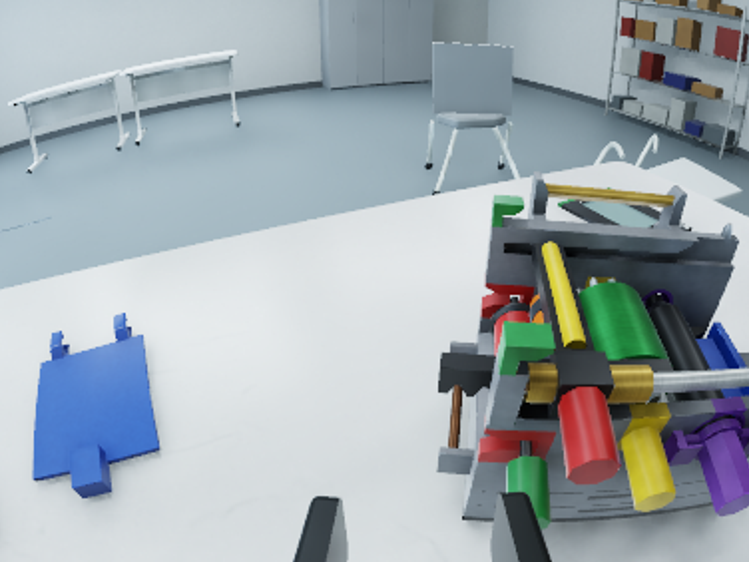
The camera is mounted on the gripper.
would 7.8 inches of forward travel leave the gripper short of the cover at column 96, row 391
No
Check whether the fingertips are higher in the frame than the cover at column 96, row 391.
No
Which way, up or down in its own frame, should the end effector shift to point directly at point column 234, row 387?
Down
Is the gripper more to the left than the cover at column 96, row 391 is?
No
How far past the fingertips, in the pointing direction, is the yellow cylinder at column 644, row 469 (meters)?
0.043 meters
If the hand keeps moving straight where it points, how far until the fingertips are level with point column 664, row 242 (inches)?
5.4 inches
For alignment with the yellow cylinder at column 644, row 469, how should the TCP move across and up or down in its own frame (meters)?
Right 0.086 meters / down 0.031 meters
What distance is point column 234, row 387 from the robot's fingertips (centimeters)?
24.5 centimeters
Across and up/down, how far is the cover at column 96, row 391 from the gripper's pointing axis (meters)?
Left 0.241 meters / down 0.079 meters
